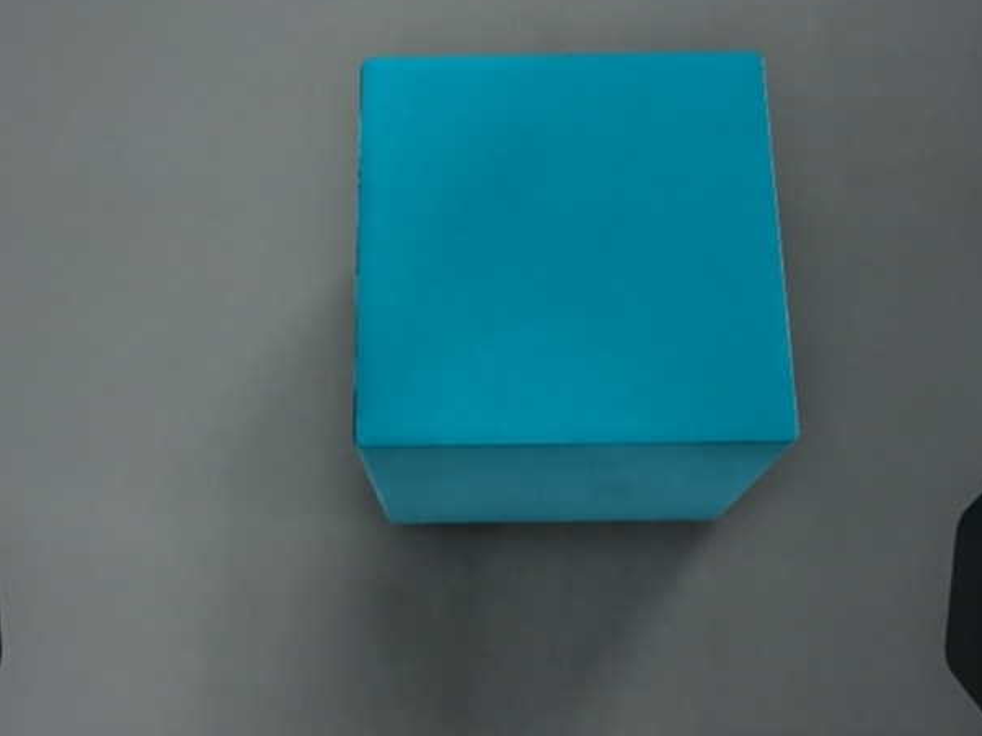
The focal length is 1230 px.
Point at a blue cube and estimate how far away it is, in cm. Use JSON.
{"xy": [623, 302], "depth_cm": 11.3}
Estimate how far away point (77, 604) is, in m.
0.145
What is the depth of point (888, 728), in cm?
13.9
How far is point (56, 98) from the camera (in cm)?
16.6
